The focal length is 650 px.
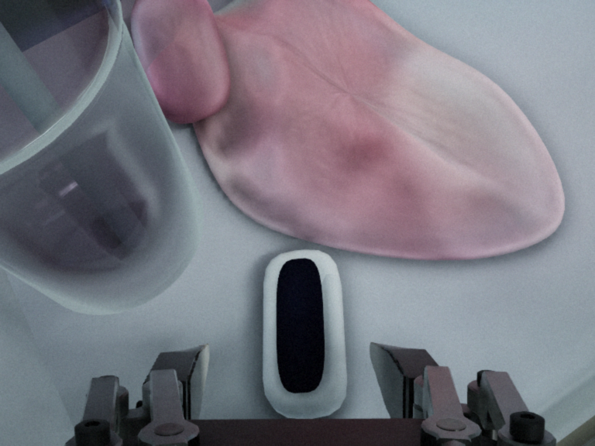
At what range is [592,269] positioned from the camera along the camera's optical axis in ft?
0.825

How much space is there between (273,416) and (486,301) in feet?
0.305

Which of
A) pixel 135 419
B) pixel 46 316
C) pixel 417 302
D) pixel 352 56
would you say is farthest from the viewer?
pixel 352 56

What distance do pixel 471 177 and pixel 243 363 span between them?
0.379 ft

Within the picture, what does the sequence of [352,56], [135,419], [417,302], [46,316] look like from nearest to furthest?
[135,419] < [417,302] < [46,316] < [352,56]

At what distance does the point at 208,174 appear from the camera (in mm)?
304

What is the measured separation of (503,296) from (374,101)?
10.1cm

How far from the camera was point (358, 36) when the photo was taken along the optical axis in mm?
307

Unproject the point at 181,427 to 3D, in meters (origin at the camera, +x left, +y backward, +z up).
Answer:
(0.021, -0.120, -0.037)

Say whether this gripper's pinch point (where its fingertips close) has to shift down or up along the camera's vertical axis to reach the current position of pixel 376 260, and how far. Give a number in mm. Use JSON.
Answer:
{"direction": "up", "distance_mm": 30}

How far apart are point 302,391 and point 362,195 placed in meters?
0.084

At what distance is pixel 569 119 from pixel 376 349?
5.65 inches

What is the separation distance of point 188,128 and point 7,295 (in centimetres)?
11.2

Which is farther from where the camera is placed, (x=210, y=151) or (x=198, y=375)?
(x=210, y=151)

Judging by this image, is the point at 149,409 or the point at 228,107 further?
the point at 228,107

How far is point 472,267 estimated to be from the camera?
26.0 cm

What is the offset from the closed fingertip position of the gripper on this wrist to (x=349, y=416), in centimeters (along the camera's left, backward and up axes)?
(-2.2, -0.9, -2.6)

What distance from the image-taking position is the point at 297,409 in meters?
0.229

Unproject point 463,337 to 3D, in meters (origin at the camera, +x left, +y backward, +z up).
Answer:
(-0.063, -0.247, -0.043)

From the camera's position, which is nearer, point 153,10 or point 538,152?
point 538,152

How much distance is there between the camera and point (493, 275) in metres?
0.257

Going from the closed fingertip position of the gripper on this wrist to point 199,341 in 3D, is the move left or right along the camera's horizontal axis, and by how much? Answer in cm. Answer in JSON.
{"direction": "left", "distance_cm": 3.7}

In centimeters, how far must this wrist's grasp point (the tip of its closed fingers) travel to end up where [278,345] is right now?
0.8

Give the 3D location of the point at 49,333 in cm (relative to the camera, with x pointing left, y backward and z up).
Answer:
(10.6, -27.9, -4.7)

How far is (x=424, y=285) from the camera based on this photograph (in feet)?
0.853

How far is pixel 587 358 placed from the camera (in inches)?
9.36

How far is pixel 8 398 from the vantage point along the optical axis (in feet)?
0.710
